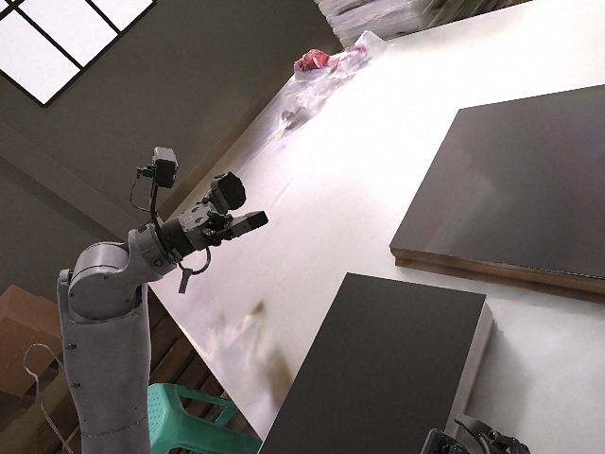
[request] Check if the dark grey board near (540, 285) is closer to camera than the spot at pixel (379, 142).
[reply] Yes
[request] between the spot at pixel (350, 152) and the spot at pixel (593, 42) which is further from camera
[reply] The spot at pixel (350, 152)
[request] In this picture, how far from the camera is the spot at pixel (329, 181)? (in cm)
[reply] 105.9 centimeters
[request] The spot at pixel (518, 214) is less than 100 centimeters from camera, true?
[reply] Yes
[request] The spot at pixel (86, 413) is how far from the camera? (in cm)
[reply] 47.1 centimeters
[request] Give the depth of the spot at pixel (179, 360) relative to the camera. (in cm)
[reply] 209.8 centimeters
